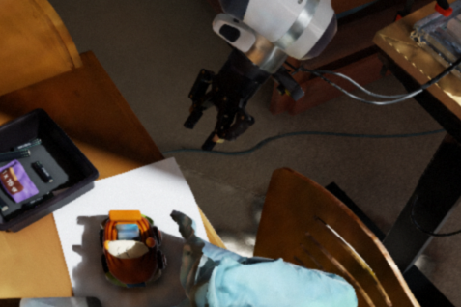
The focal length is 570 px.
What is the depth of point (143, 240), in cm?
85.0
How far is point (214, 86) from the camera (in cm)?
100.2
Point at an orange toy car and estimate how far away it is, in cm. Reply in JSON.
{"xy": [133, 252], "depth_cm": 82.8}
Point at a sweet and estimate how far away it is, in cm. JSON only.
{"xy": [18, 182], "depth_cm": 90.6}
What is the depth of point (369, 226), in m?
1.75
